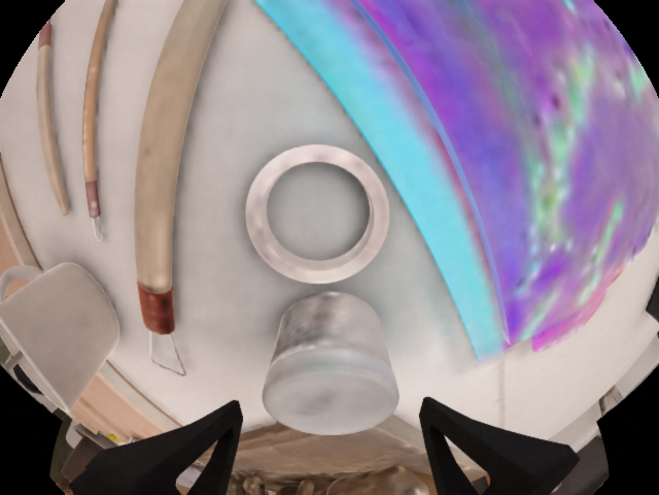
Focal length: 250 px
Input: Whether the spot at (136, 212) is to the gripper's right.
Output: Nope
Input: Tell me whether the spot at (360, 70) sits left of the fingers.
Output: Nope
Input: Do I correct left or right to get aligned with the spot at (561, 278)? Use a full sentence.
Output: To bring the tool in line with the spot at (561, 278), nudge it right.
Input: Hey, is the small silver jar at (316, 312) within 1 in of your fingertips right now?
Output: Nope
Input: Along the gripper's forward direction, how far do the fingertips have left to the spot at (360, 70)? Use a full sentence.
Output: The approach-axis offset between the TCP and the spot at (360, 70) is 9 mm.
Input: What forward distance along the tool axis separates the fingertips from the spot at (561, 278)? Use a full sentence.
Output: For the fingertips to be even with the spot at (561, 278), the arm must advance 20 mm.
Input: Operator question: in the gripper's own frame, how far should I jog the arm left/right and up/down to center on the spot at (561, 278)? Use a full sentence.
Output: To center the spot at (561, 278) on the tool axis, the gripper moves 151 mm to the right and 57 mm up.
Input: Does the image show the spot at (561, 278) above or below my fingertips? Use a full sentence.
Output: The spot at (561, 278) appears above the fingertips in the image.
